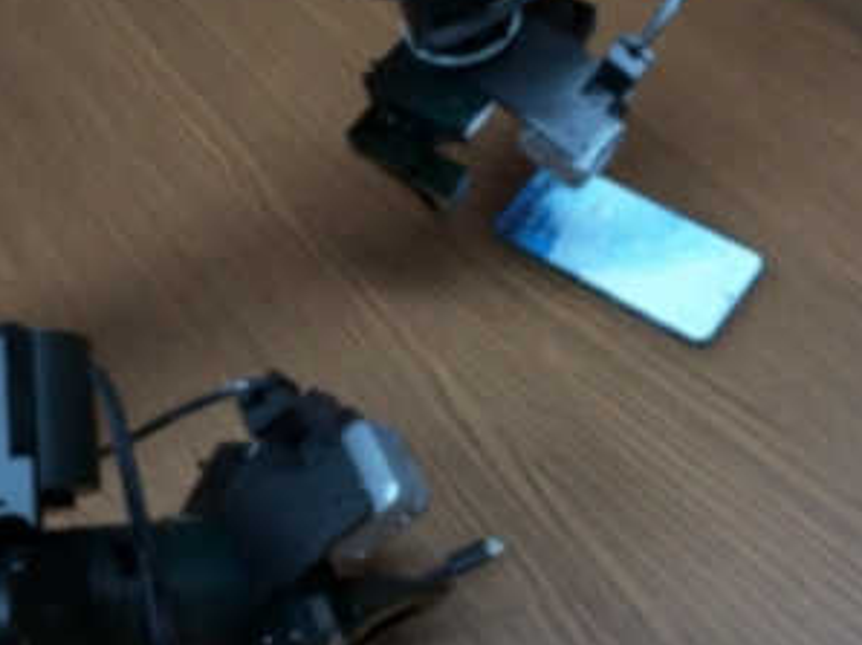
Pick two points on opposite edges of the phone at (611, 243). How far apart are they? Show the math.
True size ≈ 15.8 cm
Endpoints: (515, 195), (737, 306)
Size in pixels = √((737 - 515)² + (306 - 195)²) = 248 px
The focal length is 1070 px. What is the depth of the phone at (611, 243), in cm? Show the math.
Depth = focal length × true size / size in pixels = 1070 × 15.8 / 248 = 68.2 cm
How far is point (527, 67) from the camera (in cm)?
53.3
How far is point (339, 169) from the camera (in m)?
0.71
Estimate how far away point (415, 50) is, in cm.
53.6
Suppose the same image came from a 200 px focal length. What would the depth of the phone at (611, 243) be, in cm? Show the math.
Depth = focal length × true size / size in pixels = 200 × 15.8 / 248 = 12.7 cm
